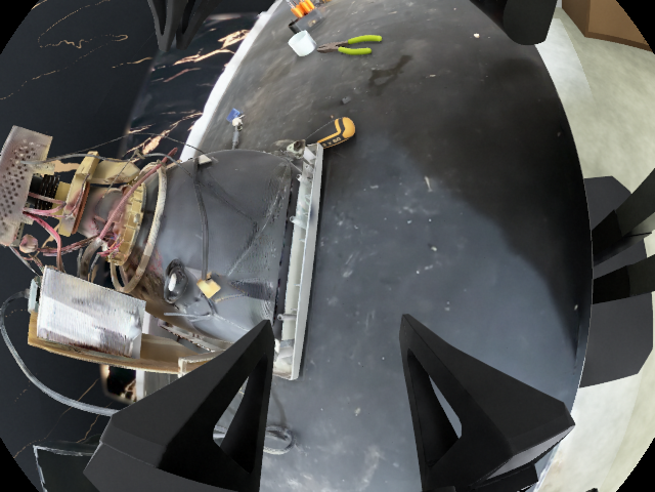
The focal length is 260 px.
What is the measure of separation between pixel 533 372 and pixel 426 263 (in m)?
0.153

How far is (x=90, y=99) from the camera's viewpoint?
346mm

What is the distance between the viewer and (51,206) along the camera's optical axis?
6.12 inches

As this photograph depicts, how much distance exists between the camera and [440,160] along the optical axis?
0.264 meters

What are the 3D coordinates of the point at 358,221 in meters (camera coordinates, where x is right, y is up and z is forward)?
(0.036, 0.028, 0.300)

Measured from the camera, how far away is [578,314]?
152 millimetres

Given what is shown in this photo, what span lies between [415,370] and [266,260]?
20.3cm

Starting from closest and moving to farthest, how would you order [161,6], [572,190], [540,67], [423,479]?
[423,479], [161,6], [572,190], [540,67]

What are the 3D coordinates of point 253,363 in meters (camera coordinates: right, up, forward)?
(-0.025, -0.040, 0.081)

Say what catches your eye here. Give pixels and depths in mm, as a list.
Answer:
- green handled pliers [323,48]: 434 mm
- black screwdriver stand [303,24]: 504 mm
- thick grey cable [87,407]: 114 mm
- thin cable [200,194]: 202 mm

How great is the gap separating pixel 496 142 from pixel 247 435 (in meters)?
0.324

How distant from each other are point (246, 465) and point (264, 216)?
23.0cm

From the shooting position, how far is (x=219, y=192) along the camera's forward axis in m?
0.242

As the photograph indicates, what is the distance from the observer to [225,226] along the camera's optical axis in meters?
0.239

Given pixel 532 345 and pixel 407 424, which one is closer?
pixel 532 345

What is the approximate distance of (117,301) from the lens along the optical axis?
0.163 metres

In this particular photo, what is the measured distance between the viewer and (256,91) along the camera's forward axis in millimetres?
539

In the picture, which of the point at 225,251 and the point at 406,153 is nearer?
the point at 225,251
